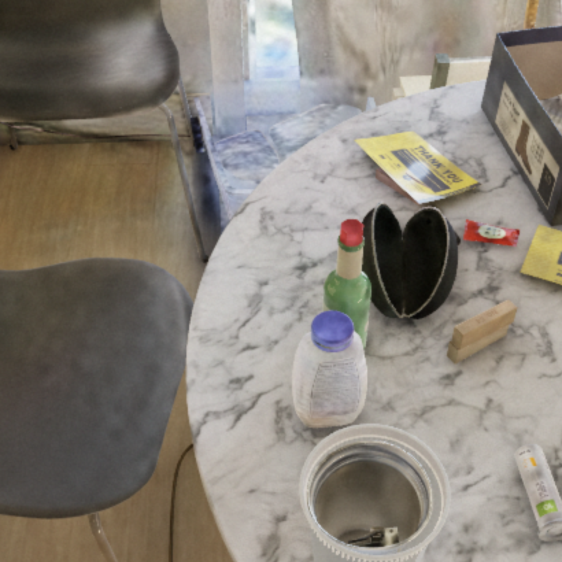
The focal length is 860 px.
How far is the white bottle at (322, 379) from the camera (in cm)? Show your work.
Real span: about 7.2 cm
Opposite edges: (291, 379), (367, 379)
Span in pixels = 367 - 291 = 76 px
Depth = focal length * real span / span in pixels = 860 * 7.2 / 76 = 81.5 cm
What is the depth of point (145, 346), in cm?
131.6
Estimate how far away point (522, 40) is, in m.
1.205
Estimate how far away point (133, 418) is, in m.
1.226
